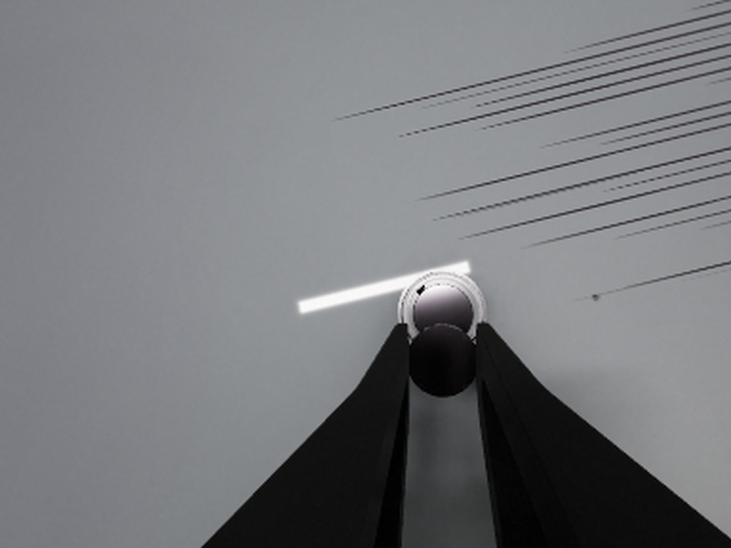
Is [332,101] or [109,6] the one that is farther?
[109,6]

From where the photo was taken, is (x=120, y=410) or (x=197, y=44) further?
(x=197, y=44)

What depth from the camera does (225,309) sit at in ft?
0.477

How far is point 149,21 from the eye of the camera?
0.171 m

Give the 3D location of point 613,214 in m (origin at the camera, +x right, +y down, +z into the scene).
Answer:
(0.087, -0.021, 0.130)

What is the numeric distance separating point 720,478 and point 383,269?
0.410 ft

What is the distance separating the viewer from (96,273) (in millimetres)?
155

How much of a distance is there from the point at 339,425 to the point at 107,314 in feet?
0.404

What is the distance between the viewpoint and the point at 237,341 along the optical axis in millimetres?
143

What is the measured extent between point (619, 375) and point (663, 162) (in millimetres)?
77

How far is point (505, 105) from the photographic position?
14.2cm

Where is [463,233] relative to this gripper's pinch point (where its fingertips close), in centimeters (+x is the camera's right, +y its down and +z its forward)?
(1.3, -3.3, 2.8)

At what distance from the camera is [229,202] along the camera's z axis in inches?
5.98

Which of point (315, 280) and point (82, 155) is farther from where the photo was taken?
point (82, 155)

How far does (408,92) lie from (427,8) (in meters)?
0.037

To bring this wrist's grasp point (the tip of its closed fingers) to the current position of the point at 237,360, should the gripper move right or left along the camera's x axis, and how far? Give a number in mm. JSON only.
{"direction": "left", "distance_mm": 65}

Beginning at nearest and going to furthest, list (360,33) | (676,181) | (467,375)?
1. (467,375)
2. (676,181)
3. (360,33)

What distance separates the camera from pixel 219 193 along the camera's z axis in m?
0.153

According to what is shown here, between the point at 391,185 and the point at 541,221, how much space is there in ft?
0.180

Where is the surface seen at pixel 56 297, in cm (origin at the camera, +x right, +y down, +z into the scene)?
(-11.0, 0.9, 15.6)

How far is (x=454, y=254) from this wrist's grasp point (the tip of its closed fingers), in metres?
0.039

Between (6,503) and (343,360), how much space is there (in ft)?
0.397

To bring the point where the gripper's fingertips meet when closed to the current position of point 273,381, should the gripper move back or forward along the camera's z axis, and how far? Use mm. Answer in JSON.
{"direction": "forward", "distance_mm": 30}

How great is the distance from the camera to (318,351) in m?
0.138

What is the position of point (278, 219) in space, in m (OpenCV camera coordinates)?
(-0.031, -0.020, 0.148)

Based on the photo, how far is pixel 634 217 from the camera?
128 mm

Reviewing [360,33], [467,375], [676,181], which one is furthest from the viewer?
[360,33]
